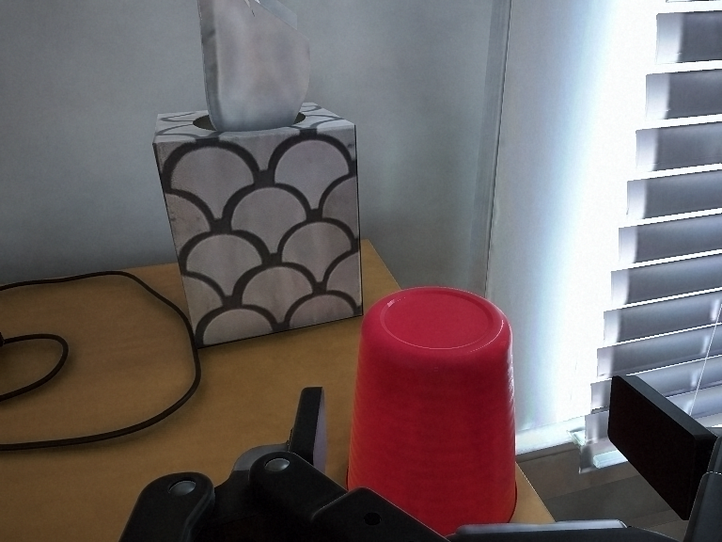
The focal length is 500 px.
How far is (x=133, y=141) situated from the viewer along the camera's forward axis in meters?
0.434

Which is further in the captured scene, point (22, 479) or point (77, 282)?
point (77, 282)

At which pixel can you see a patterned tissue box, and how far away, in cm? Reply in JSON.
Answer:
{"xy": [295, 219], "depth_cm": 30.6}

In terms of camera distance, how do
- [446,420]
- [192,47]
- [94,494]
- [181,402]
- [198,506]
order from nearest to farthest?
[198,506]
[446,420]
[94,494]
[181,402]
[192,47]

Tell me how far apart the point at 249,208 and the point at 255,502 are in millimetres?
213

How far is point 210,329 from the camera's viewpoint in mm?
318

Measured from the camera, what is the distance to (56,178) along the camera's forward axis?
1.424 feet

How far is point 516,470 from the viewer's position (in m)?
0.226

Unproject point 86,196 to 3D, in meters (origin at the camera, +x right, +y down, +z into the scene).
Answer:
(-0.243, -0.066, 0.445)

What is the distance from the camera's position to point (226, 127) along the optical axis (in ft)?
0.954

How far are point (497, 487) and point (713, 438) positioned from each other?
0.299 feet

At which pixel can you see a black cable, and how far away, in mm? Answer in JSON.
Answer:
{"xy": [171, 409], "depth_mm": 260}

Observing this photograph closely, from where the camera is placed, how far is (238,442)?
24.8 cm

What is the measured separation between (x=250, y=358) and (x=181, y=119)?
0.530 ft

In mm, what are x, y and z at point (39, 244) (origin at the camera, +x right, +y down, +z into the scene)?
(-291, -24, 455)

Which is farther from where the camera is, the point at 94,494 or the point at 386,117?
the point at 386,117

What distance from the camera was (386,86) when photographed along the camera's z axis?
0.458 m

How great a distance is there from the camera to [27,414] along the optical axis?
27.1cm

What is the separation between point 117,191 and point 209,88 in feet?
0.718
